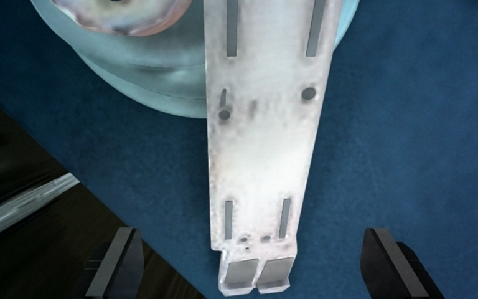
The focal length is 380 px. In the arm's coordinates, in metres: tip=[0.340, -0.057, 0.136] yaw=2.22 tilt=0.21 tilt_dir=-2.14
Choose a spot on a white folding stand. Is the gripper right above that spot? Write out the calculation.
White folding stand: pixel (286, 83)
Where the gripper would land: (257, 179)
Offset right in the image ≈ 0.016 m
Offset up in the image ≈ 0.059 m
Image right, in the arm's axes = (cos(yaw), sin(yaw)) = (cos(2.22), sin(2.22)) = (-0.605, 0.797)
Image up, in the arm's axes = (-sin(yaw), cos(yaw)) = (-0.797, -0.605)
Move = offset right × image right + offset up × image up = 0.016 × (-0.605, 0.797) + 0.059 × (-0.797, -0.605) = (-0.057, -0.023) m
New position = tip + move = (0.340, -0.057) + (-0.057, -0.023) = (0.283, -0.080) m
Distance to move = √((-0.057)² + (-0.023)²) = 0.061 m
Lined up (within 0.02 m)? 0.061 ≥ 0.02, so no
